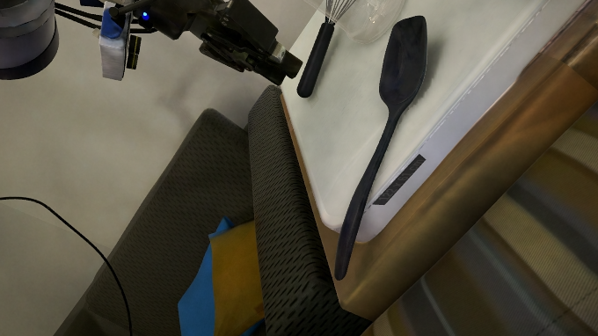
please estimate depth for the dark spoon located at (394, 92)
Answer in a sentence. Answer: It's 417 millimeters away.
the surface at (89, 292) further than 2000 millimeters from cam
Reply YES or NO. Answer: NO
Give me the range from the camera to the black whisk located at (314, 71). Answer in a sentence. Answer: I'd estimate 638 millimeters.
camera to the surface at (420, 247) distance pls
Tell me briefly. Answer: Maybe 382 millimeters.
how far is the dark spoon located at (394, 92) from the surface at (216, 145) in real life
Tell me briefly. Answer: ~646 millimeters
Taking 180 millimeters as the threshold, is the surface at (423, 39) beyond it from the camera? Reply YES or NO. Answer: YES
